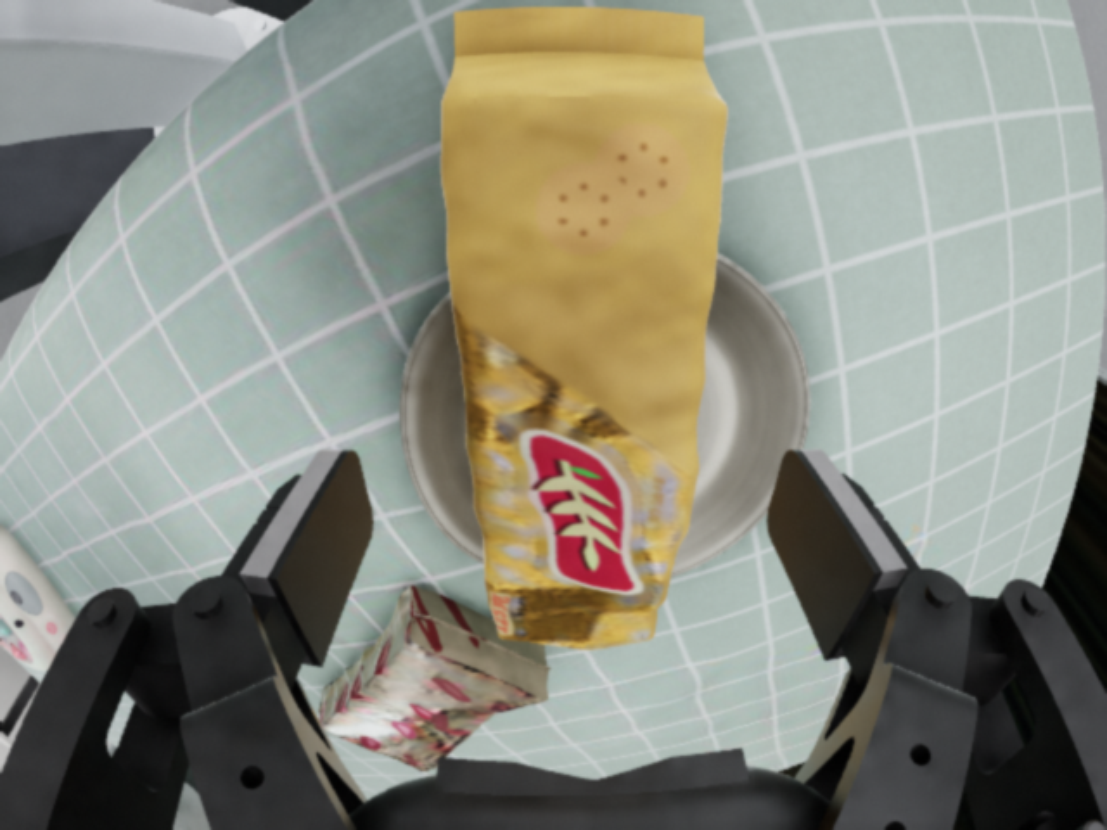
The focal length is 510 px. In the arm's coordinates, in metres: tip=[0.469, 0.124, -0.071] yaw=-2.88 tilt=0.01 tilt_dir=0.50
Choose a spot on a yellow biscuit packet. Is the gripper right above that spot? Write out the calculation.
Yellow biscuit packet: at (580, 332)
Spot straight below the gripper: (571, 435)
Offset right in the image ≈ 0.002 m
Offset up in the image ≈ 0.025 m
Image right, in the arm's axes = (cos(yaw), sin(yaw)) = (cos(-2.88), sin(-2.88)) = (-0.966, -0.259)
Image up, in the arm's axes = (-sin(yaw), cos(yaw)) = (0.259, -0.966)
Move = offset right × image right + offset up × image up = 0.002 × (-0.966, -0.259) + 0.025 × (0.259, -0.966) = (0.005, -0.025) m
Goal = tip + move = (0.469, 0.124) + (0.005, -0.025) = (0.474, 0.099) m
Length of the move = √(0.005² + (-0.025)²) = 0.025 m
Lined up (within 0.02 m)? 0.025 ≥ 0.02, so no
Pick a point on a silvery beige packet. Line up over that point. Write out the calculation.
Silvery beige packet: at (426, 716)
Spot straight below the gripper: (571, 435)
Offset right in the image ≈ -0.071 m
Offset up in the image ≈ -0.188 m
Image right, in the arm's axes = (cos(yaw), sin(yaw)) = (cos(-2.88), sin(-2.88)) = (-0.966, -0.259)
Image up, in the arm's axes = (-sin(yaw), cos(yaw)) = (0.259, -0.966)
Move = offset right × image right + offset up × image up = -0.071 × (-0.966, -0.259) + (-0.188) × (0.259, -0.966) = (0.020, 0.200) m
Goal = tip + move = (0.469, 0.124) + (0.020, 0.200) = (0.489, 0.324) m
Length of the move = √(0.020² + 0.200²) = 0.201 m
Already lined up (within 0.02 m)? 0.201 ≥ 0.02, so no
